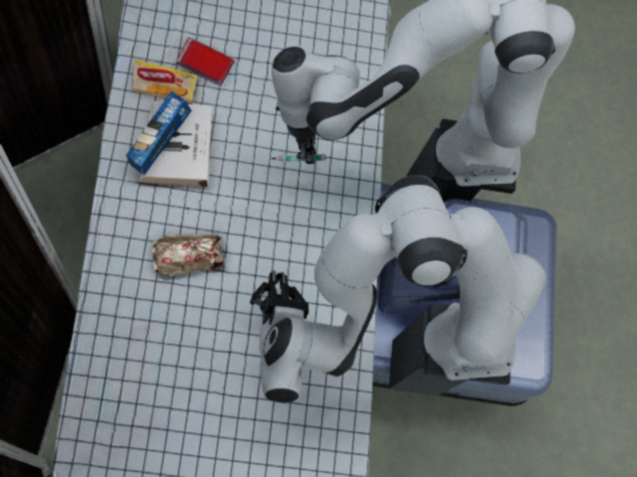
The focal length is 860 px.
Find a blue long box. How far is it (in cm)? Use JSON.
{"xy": [139, 157], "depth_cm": 202.0}
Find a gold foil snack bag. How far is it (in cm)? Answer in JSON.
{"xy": [190, 258], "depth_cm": 202.0}
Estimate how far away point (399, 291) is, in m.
2.306
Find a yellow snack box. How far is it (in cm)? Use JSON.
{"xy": [141, 82], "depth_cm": 216.1}
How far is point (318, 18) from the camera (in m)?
2.313
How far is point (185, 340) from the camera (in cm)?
199.5
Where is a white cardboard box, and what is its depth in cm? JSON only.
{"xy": [184, 152], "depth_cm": 209.0}
